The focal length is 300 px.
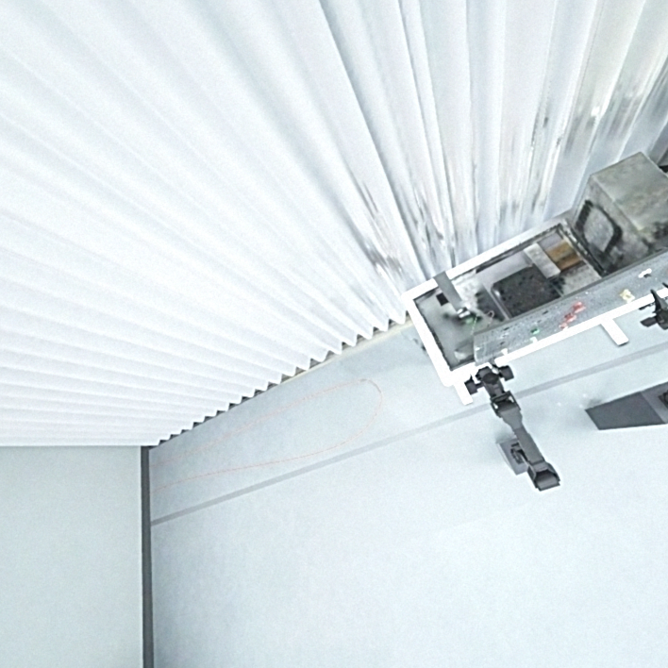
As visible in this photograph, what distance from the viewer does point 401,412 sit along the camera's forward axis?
96.19 inches

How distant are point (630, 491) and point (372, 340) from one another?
76.17 inches

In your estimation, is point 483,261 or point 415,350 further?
point 415,350

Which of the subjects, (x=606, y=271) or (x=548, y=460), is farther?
(x=548, y=460)

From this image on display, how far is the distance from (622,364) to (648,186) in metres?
1.294

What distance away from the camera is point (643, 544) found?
162.3cm

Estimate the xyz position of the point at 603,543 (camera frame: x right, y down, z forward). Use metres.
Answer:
(1.600, 1.220, 1.698)

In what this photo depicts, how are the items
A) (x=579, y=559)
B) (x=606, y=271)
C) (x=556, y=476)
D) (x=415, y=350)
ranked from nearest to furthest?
1. (x=556, y=476)
2. (x=606, y=271)
3. (x=579, y=559)
4. (x=415, y=350)

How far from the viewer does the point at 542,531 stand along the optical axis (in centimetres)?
183.6

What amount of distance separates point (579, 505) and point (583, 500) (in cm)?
3.7

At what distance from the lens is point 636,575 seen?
160.5cm

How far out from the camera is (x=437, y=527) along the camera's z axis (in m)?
2.098

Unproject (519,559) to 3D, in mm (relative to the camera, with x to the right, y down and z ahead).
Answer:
(1193, 1407, 1849)

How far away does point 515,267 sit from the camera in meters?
1.573

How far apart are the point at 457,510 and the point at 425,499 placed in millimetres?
214

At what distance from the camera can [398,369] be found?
2.562 meters

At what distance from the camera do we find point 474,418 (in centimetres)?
219.2

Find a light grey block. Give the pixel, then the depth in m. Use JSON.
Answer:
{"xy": [537, 252], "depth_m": 1.499}
